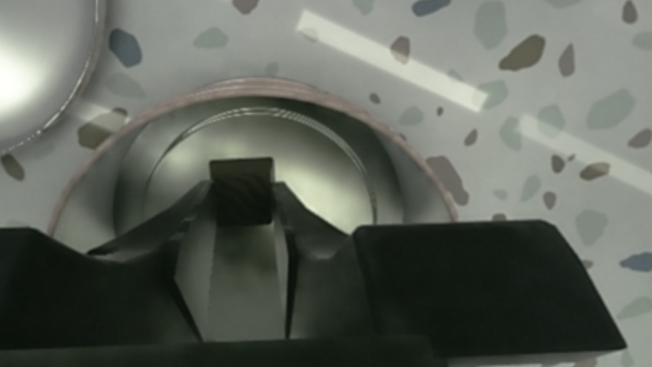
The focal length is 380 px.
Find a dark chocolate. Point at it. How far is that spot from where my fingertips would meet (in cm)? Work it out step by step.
Where the fingertips would meet: at (240, 178), depth ≈ 14.5 cm
Dark chocolate: at (234, 196), depth ≈ 15.1 cm
Forward = object depth - fingertip depth = 15.1 - 14.5 = 0.6 cm
Right of the fingertips ≈ -0.3 cm
Down from the fingertips ≈ 0.7 cm
Distance = √(forward² + right² + down²) = √(0.6² + (-0.3)² + 0.7²) = 1.0 cm
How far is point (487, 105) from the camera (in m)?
0.17
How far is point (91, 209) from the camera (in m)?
0.14
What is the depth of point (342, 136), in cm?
16.3
